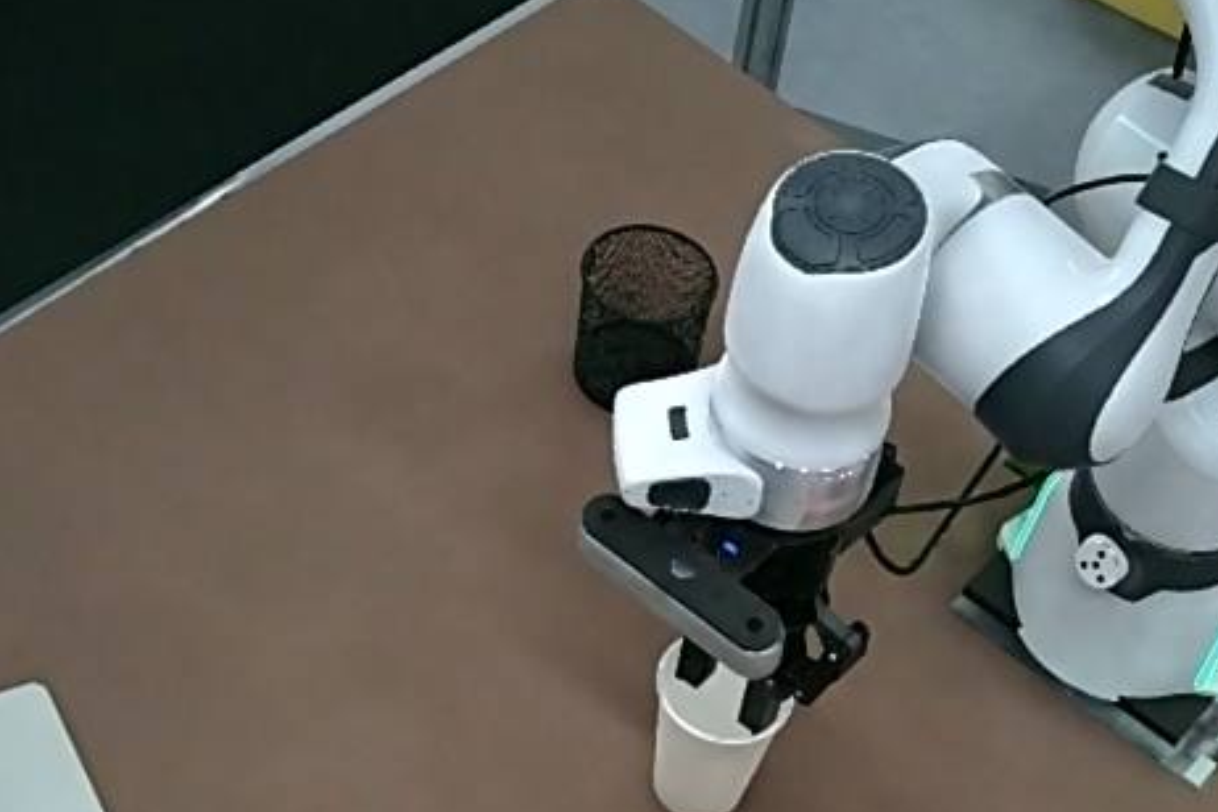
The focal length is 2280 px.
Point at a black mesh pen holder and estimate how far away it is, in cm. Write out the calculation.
Position in the image: (607, 354)
Opposite edges: (580, 314), (706, 324)
Span in pixels = √((706 − 580)² + (324 − 314)²) = 126 px
Real span ≈ 8.2 cm
Distance from the camera = focal length × real span ÷ span in pixels = 2280 × 8.2 ÷ 126 = 148.4 cm
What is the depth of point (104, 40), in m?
2.695
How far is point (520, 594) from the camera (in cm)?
143.1
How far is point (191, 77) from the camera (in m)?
2.687
